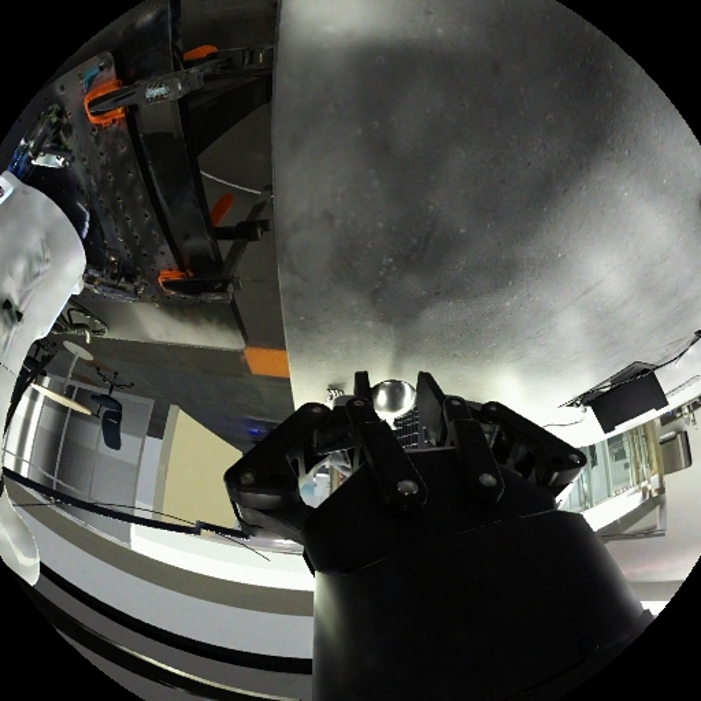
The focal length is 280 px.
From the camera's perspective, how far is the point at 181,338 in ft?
1.364

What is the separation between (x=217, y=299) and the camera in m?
0.264

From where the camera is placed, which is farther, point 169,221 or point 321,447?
point 169,221

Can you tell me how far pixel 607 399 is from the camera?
0.445 meters

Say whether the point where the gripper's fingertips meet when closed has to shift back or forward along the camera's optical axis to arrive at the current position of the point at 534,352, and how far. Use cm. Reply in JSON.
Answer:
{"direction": "forward", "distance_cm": 12.2}

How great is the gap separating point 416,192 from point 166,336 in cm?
44.9

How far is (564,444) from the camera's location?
0.289 feet

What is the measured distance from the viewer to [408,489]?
0.068 m

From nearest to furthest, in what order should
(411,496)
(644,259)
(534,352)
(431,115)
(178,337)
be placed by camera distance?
(411,496), (431,115), (644,259), (534,352), (178,337)

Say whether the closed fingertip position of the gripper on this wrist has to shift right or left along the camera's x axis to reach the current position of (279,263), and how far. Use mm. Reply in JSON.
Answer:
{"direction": "left", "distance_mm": 77}

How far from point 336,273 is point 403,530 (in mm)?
178

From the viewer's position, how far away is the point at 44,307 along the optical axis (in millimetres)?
148

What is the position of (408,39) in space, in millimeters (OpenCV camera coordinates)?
(25, -134, 64)

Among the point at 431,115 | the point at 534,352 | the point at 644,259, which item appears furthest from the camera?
the point at 534,352

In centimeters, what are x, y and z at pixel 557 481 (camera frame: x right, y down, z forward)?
(7.7, 4.9, 7.6)

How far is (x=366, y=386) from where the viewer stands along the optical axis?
146 millimetres

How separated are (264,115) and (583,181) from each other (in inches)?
43.15

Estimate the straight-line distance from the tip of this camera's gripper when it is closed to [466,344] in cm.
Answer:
15.3

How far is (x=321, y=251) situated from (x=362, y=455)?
0.457ft

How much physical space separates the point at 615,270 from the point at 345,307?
254 mm

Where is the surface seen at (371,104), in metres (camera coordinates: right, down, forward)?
(0.010, -0.117, 0.097)

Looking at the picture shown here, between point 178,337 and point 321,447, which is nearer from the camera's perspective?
point 321,447

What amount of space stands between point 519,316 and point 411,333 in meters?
0.111

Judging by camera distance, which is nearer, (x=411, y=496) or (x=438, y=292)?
(x=411, y=496)

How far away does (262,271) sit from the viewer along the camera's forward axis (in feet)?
4.932

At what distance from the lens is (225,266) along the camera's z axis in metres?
0.283

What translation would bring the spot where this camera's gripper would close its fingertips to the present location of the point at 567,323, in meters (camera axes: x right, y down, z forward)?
(0.208, -0.050, 0.065)
